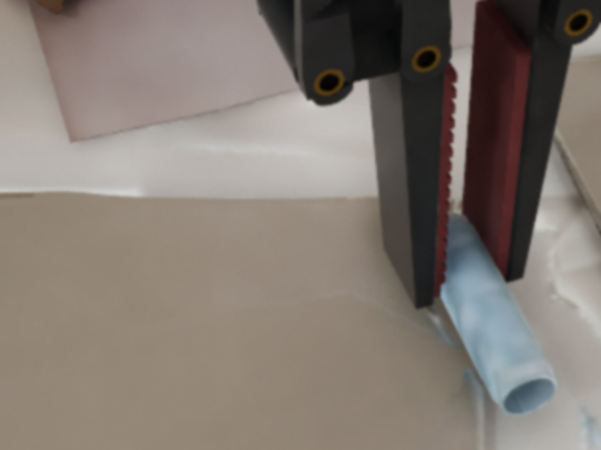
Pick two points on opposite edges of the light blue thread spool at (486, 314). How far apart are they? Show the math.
True size ≈ 1.5 cm
Opposite edges: (458, 330), (515, 299)
Size in pixels = √((515 − 458)² + (330 − 299)²) = 65 px
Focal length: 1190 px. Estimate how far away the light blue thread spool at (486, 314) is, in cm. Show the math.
Distance = focal length × true size ÷ size in pixels = 1190 × 1.5 ÷ 65 = 27.5 cm
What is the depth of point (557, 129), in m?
0.357
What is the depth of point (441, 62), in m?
0.229
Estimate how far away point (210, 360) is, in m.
0.300
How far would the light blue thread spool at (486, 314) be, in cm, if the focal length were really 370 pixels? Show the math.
Distance = focal length × true size ÷ size in pixels = 370 × 1.5 ÷ 65 = 8.5 cm
